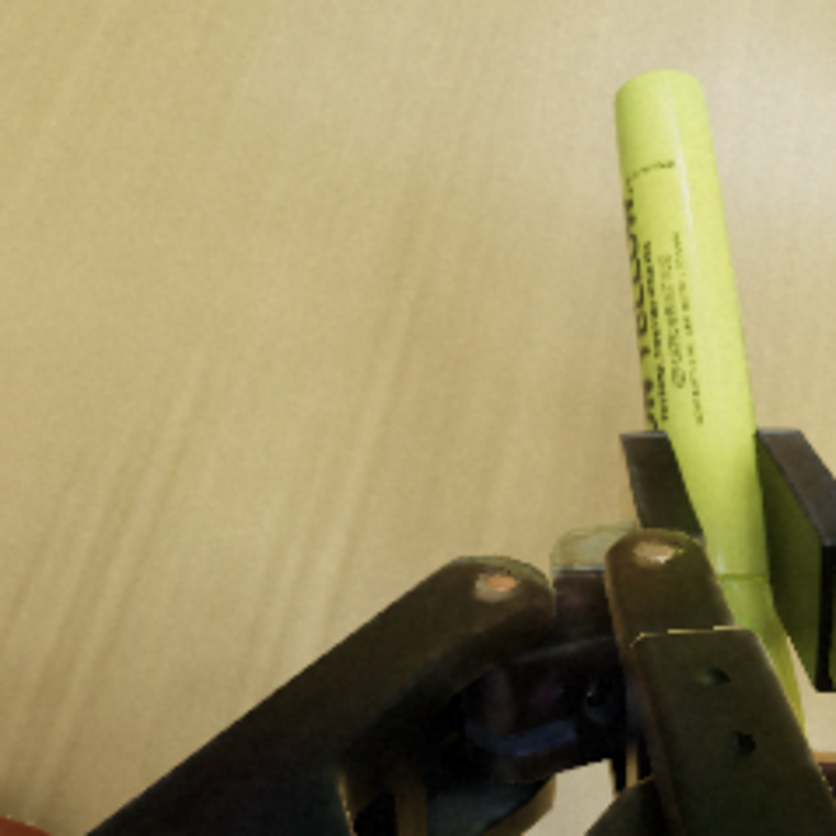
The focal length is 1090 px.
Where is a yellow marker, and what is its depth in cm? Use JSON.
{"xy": [659, 218], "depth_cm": 18.4}
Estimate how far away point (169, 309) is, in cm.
24.0
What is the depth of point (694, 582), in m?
0.117
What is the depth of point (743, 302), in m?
0.243
